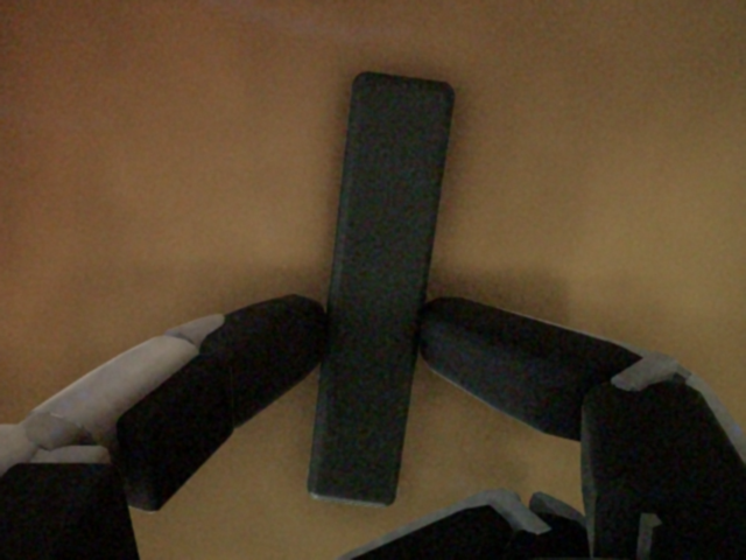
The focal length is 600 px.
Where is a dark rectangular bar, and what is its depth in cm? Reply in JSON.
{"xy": [365, 341], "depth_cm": 12.1}
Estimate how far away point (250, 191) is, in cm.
14.2
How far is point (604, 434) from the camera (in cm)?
7.7
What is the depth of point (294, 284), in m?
0.14
